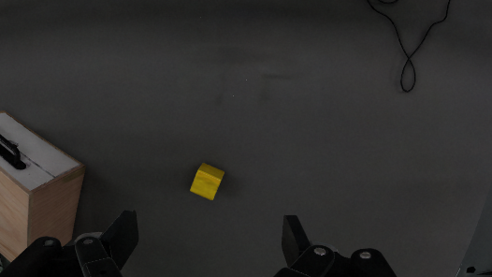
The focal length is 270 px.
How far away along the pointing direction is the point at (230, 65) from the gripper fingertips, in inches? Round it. 15 in.
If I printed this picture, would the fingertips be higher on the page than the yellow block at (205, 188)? No.
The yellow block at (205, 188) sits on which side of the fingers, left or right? That's left.
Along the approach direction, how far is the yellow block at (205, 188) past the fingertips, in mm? About 355 mm along the axis.
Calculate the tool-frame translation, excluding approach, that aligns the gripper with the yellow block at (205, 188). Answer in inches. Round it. Go 2 in to the left and 4 in down.
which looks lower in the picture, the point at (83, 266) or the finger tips The point at (83, 266) is lower in the picture.
